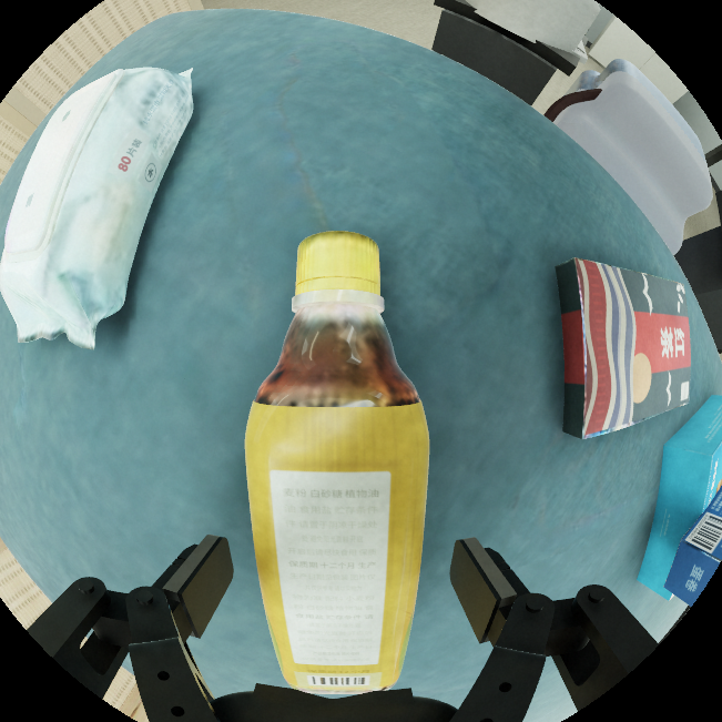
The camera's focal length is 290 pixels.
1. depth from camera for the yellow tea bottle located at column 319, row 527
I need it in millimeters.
76 mm.
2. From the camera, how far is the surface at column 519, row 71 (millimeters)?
Somewhere near 177 mm.
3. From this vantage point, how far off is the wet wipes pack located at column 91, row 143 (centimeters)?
The depth is 7.0 cm.
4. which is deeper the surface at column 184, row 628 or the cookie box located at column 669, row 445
It would be the cookie box located at column 669, row 445.
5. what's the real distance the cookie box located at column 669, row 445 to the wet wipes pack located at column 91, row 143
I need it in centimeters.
Best guess: 42.4 cm.
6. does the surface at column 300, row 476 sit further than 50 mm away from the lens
Yep.
